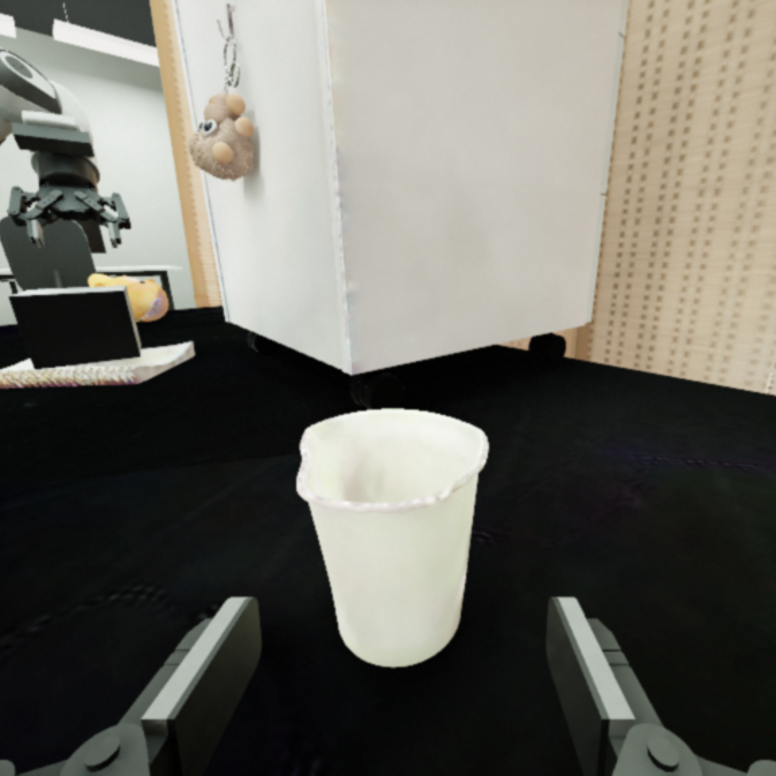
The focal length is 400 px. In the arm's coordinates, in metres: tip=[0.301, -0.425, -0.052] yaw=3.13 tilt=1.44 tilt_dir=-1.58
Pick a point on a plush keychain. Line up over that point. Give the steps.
Plush keychain: at (216, 138)
Where the gripper would land: (408, 709)
Gap right in the picture ≈ -0.193 m
Gap up in the picture ≈ 0.330 m
Picture right, in the arm's axes = (cos(yaw), sin(yaw)) = (cos(3.13), sin(3.13)) = (-1.000, 0.012)
Picture up, in the arm's axes = (-sin(yaw), cos(yaw)) = (-0.012, -1.000)
Move = gap right × picture right + gap up × picture up = -0.193 × (-1.000, 0.012) + 0.330 × (-0.012, -1.000) = (0.189, -0.332) m
Target = tip + move = (0.301, -0.425) + (0.189, -0.332) = (0.490, -0.757) m
Distance to move = √(0.189² + (-0.332)²) = 0.382 m
Lined up before moving (within 0.02 m)? 0.382 ≥ 0.02, so no
